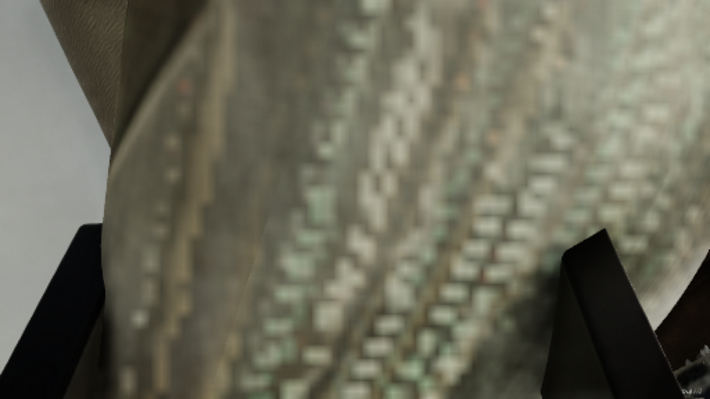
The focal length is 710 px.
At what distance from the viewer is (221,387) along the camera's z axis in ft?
0.229

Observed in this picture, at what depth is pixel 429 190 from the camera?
0.243ft

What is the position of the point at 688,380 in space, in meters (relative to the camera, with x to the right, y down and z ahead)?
(0.169, 0.092, 0.360)

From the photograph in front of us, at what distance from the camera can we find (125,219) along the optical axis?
0.079m

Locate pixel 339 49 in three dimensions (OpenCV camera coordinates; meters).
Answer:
(-0.002, -0.016, 0.074)

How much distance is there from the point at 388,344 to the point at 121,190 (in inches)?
1.38

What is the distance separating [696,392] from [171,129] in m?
0.348

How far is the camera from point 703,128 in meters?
0.098

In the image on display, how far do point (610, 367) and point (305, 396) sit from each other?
1.19 inches

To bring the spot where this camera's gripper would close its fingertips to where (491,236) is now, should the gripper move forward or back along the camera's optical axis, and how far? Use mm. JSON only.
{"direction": "back", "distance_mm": 21}

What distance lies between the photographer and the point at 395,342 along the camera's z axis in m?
0.073

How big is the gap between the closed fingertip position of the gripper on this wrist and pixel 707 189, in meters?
0.056

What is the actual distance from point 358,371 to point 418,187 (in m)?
0.020

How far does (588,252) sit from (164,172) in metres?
0.050

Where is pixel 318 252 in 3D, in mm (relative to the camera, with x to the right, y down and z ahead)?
(-4, 5, 71)

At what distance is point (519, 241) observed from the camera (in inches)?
3.14

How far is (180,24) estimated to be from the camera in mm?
80

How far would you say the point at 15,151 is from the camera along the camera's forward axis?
76.4 cm

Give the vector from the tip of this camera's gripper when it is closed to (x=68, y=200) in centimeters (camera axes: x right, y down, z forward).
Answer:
(-30.3, -0.8, 65.8)

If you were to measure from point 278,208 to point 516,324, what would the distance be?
0.032 meters

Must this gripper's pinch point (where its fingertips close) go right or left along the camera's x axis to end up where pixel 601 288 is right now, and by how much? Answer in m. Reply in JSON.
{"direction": "right", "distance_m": 0.029}

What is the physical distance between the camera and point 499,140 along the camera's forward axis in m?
0.077
